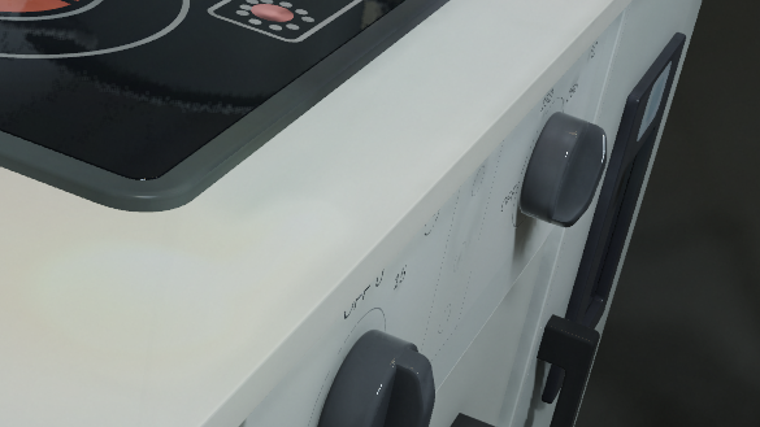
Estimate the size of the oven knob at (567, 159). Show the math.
Physical size ≈ 3.9 cm
Opposite edges: (545, 221), (583, 119)
Apparent size = √((583 - 545)² + (221 - 119)²) = 109 px
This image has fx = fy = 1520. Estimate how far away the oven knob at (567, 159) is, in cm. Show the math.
Depth = focal length × physical size / apparent size = 1520 × 3.9 / 109 = 54.4 cm
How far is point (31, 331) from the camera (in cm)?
28.8
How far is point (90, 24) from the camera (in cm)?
40.7
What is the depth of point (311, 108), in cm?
40.1
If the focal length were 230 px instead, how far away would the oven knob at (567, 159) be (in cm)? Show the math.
Depth = focal length × physical size / apparent size = 230 × 3.9 / 109 = 8.2 cm
